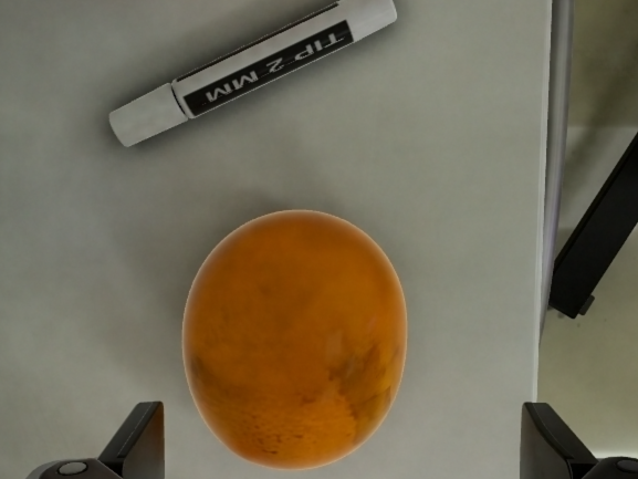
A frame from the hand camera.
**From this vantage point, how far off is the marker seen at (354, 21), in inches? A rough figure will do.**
around 10in

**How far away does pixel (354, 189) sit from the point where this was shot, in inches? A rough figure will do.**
around 11in

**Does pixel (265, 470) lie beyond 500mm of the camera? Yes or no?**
no

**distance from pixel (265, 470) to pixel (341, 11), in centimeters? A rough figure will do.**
around 19cm

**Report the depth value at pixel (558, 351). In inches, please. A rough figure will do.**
around 46in

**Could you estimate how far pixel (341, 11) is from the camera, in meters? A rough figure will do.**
around 0.27m

